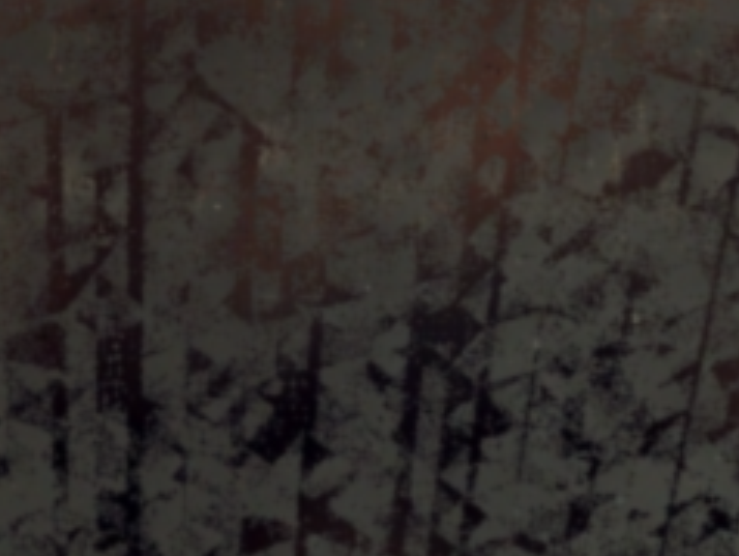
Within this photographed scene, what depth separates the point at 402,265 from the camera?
736mm

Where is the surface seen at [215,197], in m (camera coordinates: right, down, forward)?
(-0.066, -0.035, 0.709)

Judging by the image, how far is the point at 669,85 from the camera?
28.05 inches

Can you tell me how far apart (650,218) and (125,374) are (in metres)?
0.273

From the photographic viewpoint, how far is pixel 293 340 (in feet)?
2.451

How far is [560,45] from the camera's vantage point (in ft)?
2.286

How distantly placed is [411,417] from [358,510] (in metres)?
0.078

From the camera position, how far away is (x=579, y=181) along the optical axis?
729mm

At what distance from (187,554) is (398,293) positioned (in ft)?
0.562

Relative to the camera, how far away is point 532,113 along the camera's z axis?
710 millimetres

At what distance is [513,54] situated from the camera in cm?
69.6

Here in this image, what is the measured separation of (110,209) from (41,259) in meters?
0.038

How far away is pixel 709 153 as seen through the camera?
2.397ft

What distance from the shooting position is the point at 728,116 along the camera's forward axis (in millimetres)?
723

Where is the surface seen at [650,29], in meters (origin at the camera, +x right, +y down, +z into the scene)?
(0.120, -0.106, 0.699)

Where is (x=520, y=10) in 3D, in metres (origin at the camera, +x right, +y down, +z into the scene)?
(0.063, -0.112, 0.687)
